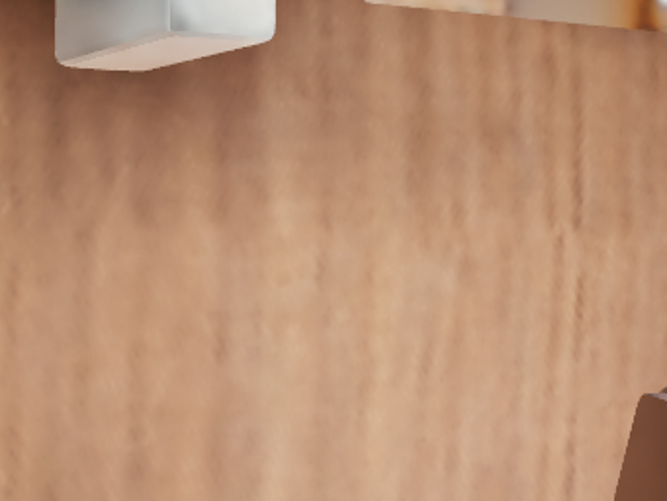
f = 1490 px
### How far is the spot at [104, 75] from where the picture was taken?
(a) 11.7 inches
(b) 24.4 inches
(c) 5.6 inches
(c)

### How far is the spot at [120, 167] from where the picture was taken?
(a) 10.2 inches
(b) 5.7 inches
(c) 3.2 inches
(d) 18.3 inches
(b)

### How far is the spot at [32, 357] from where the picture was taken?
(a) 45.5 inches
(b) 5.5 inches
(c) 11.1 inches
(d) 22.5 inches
(b)

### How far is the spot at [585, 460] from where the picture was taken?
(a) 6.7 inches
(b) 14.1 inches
(a)

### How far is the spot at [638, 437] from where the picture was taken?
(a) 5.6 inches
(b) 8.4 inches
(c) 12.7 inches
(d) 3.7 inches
(d)

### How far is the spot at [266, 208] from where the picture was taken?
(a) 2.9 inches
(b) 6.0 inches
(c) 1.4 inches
(b)

